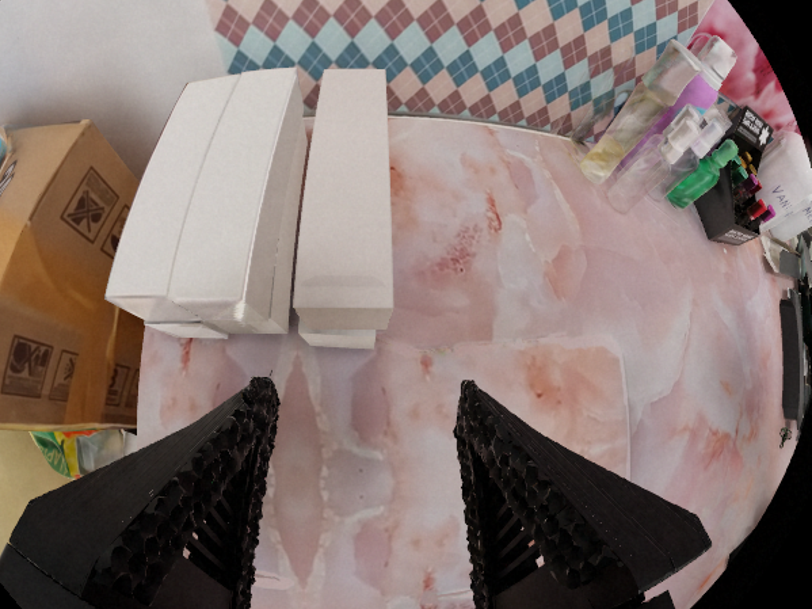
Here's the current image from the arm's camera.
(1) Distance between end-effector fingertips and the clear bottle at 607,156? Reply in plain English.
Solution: The gap from the gripper tips to the clear bottle at 607,156 is around 29.4 cm.
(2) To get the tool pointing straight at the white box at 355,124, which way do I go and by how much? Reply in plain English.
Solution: To aim the arm at the white box at 355,124, jog it 0.7 cm to the left and 8.0 cm up.
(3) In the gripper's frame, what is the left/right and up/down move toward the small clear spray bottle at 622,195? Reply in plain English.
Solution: You point straight at the small clear spray bottle at 622,195 after moving 23.3 cm to the right and 4.4 cm up.
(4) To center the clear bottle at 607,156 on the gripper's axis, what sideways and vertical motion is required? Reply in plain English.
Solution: To line the gripper up with the clear bottle at 607,156 in its own frame, it should move 21.4 cm to the right and 7.8 cm up.
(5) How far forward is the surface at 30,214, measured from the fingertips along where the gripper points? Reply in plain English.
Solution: Measured along the approach axis, the fingertips are short of the surface at 30,214 by 6.8 cm.
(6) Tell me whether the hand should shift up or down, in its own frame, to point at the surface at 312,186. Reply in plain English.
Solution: In the gripper's frame, pointing straight at the surface at 312,186 requires the gripper to move up.
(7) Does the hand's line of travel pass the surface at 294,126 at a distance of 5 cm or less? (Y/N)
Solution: N
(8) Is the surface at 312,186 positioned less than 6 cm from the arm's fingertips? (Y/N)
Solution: N
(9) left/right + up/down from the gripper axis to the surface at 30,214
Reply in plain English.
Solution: The sideways and vertical offset from the gripper's axis to the surface at 30,214 is 23.0 cm to the left and 6.1 cm up.
